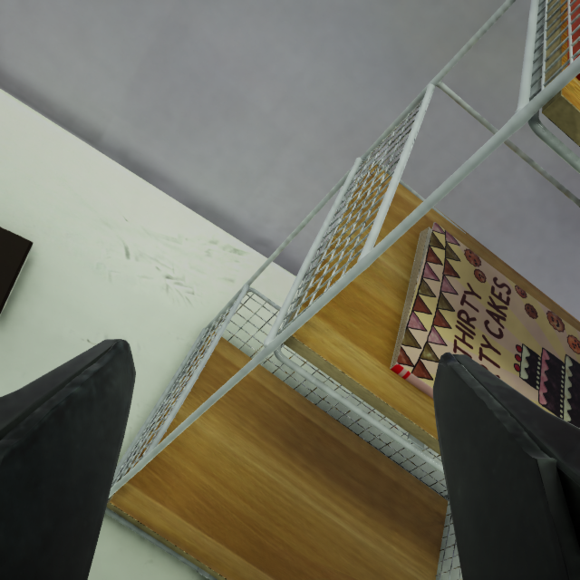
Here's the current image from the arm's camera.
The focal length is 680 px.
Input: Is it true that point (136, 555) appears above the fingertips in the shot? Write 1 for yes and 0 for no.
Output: 0
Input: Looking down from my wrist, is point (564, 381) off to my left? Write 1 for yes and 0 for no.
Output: 0
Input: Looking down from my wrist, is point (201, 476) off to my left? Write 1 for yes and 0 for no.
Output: 1
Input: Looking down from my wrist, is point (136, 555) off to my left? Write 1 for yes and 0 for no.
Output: 1
